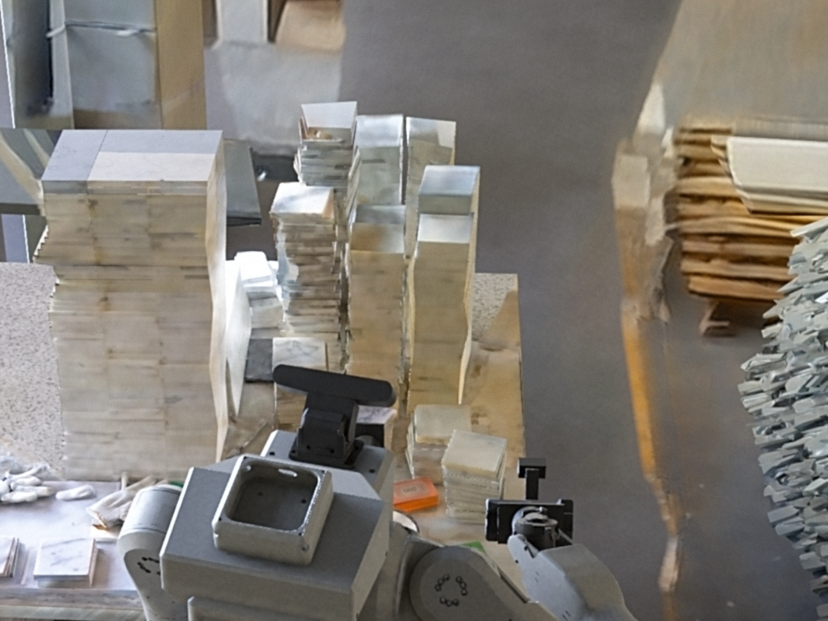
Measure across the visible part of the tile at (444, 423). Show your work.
Actual size ≈ 10.8 cm
Opposite edges: (415, 424), (471, 423)
Apparent size = sqrt((471 - 415)^2 + (424 - 423)^2) = 56 px
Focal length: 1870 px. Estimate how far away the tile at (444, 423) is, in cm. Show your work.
Distance from the camera = focal length * actual size / apparent size = 1870 * 10.8 / 56 = 360.6 cm
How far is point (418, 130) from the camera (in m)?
3.77
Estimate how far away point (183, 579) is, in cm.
241.7
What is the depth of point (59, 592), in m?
3.37
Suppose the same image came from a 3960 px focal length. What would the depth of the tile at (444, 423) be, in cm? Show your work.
Distance from the camera = focal length * actual size / apparent size = 3960 * 10.8 / 56 = 763.7 cm
